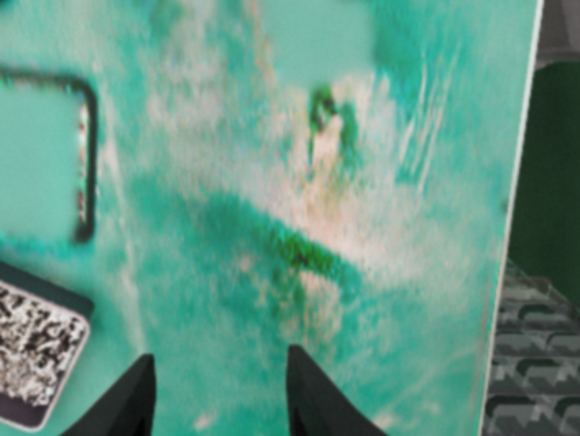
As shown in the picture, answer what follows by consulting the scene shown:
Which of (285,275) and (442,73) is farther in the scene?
(285,275)

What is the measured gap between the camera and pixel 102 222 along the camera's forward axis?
0.19 meters

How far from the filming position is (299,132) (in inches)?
7.36

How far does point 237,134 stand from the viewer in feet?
0.60

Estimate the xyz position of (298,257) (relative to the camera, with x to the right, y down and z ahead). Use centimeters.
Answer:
(0.3, 1.9, 20.9)

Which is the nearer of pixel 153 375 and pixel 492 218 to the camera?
pixel 153 375

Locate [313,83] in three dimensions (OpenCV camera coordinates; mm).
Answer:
(9, -58, 180)

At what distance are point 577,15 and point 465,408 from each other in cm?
54.5

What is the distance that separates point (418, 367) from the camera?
0.792 feet

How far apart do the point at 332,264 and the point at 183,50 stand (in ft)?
0.40

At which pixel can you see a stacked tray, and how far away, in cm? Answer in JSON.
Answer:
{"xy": [531, 362], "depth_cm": 61.9}

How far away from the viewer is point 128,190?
185 millimetres

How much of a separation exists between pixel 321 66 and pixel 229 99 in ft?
0.14

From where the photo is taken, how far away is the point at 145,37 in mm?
164

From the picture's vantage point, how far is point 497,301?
233 mm

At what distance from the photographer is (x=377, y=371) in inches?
9.41

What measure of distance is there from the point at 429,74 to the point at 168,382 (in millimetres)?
199

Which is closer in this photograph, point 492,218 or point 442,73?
point 442,73
